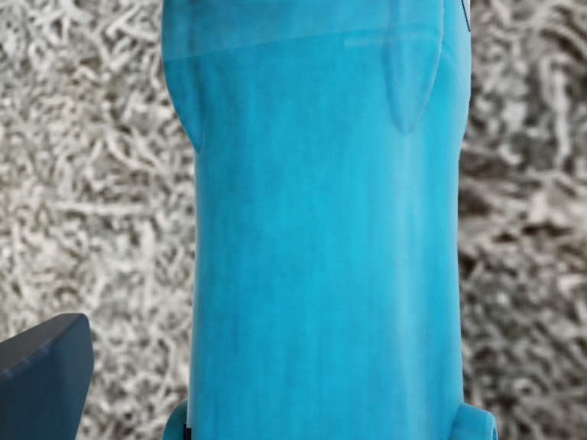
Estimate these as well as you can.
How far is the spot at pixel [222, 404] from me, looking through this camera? About 0.123 metres
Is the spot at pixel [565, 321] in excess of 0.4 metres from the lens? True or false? False
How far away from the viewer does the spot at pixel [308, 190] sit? About 0.122 metres
